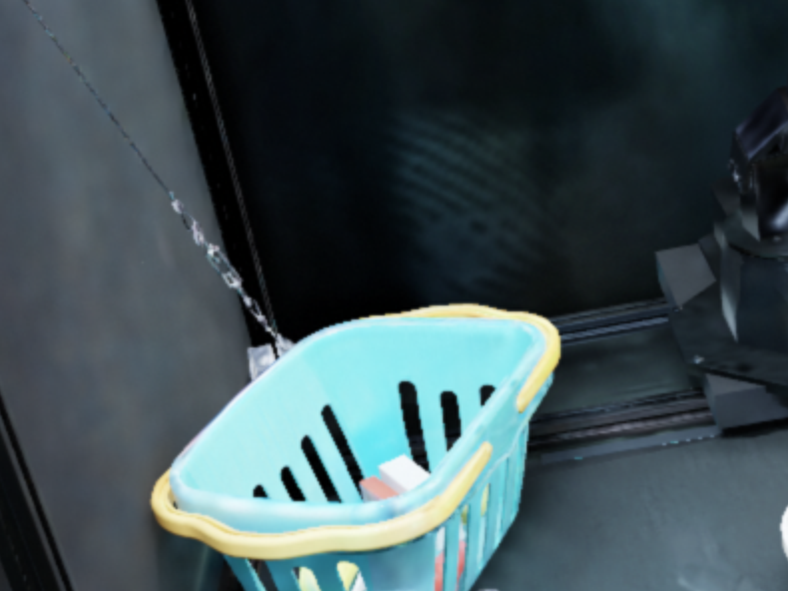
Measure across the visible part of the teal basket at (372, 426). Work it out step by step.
Actual span ≈ 19.7 cm
Edge pixels: (285, 353), (490, 559)
Span in pixels = √((490 − 285)² + (559 − 353)²) = 291 px
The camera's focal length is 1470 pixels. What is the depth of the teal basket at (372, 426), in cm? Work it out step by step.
Distance from the camera = focal length × actual span ÷ span in pixels = 1470 × 19.7 ÷ 291 = 99.5 cm
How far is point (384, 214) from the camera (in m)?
1.195
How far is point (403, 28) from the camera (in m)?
1.111
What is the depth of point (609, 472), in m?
1.027
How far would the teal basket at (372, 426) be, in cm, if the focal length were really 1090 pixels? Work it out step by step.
Distance from the camera = focal length × actual span ÷ span in pixels = 1090 × 19.7 ÷ 291 = 73.8 cm
